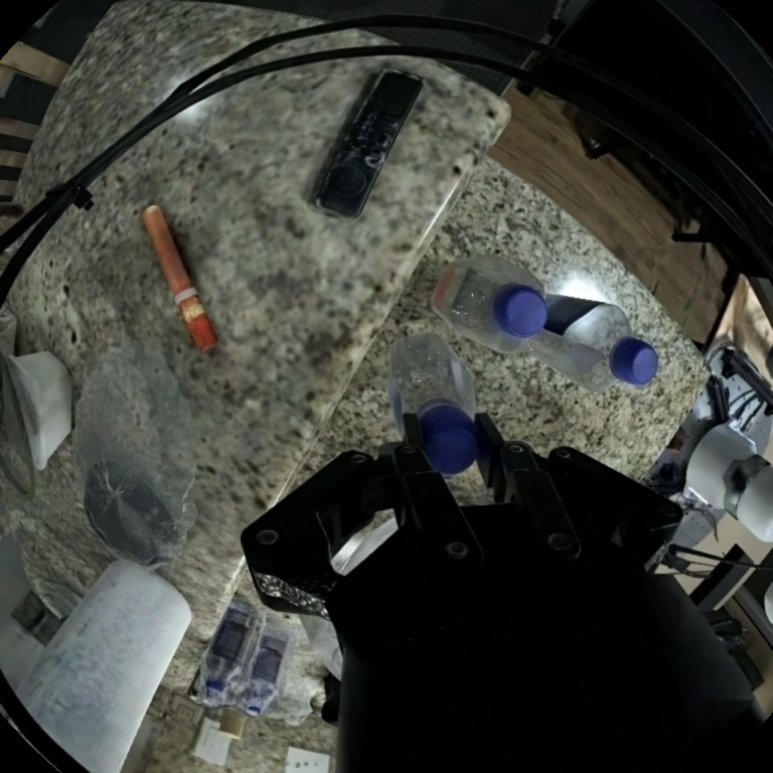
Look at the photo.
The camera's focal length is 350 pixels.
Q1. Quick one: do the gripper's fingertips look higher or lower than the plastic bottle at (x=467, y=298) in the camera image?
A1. lower

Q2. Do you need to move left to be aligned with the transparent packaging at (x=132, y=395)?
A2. yes

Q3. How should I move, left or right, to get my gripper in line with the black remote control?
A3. left

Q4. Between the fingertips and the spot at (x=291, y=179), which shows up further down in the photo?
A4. the fingertips

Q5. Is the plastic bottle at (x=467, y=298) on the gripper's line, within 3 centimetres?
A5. no

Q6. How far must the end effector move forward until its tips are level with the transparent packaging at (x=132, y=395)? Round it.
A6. 6 centimetres

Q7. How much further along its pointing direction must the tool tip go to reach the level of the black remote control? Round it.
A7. 8 centimetres

